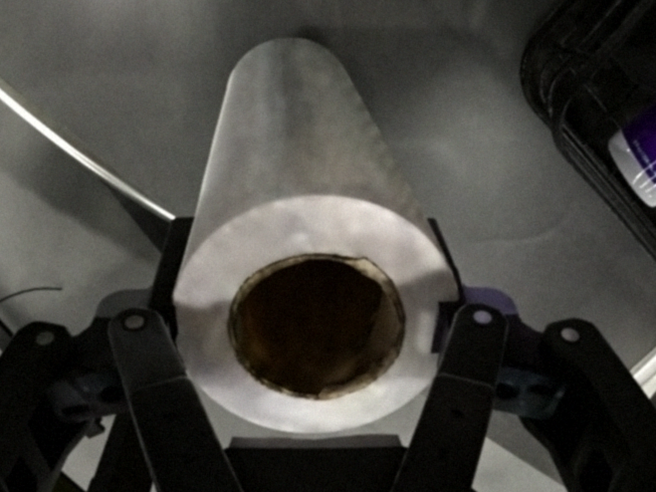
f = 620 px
After going 5.8 in forward, am I still short of the black dish rack located at (585, 72)? Answer in JSON.
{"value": false}
Should you shift left or right to be lined up with the black dish rack located at (585, 72)? Answer in JSON.
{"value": "right"}
